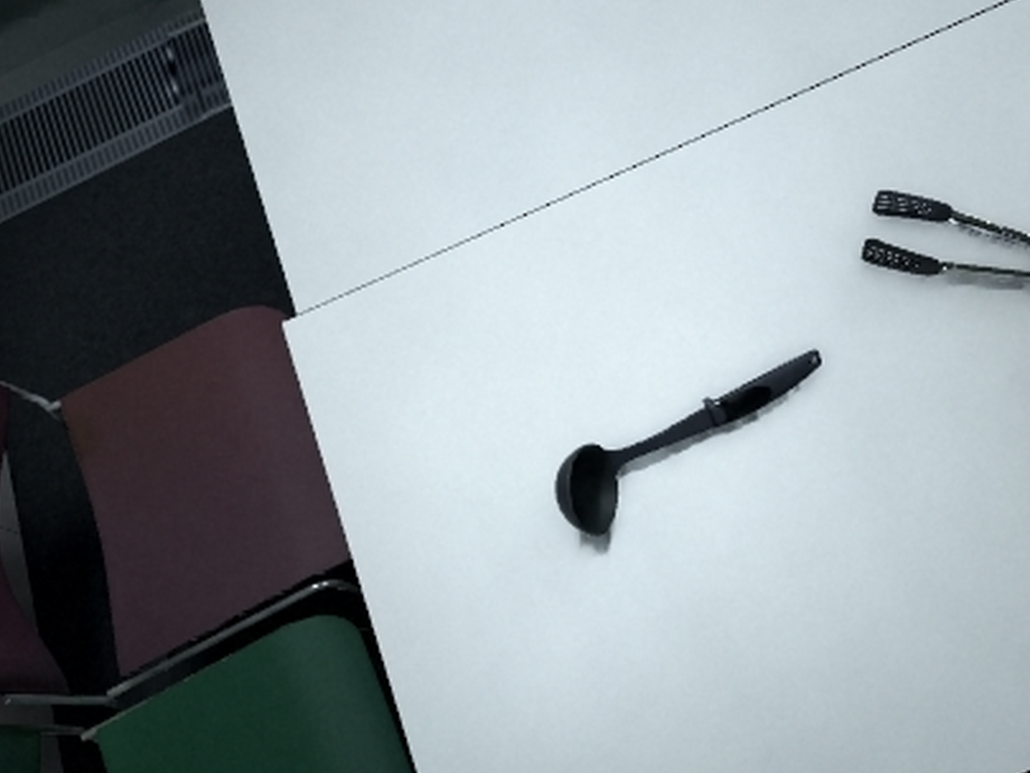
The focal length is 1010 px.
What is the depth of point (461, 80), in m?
1.302
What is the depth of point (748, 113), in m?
1.219
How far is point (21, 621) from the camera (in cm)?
130.1
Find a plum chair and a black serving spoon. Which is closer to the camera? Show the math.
Plum chair: pixel (192, 522), depth: about 142.2 cm
Black serving spoon: pixel (581, 507), depth: about 103.9 cm
Depths: 103.9 < 142.2
Closer: black serving spoon
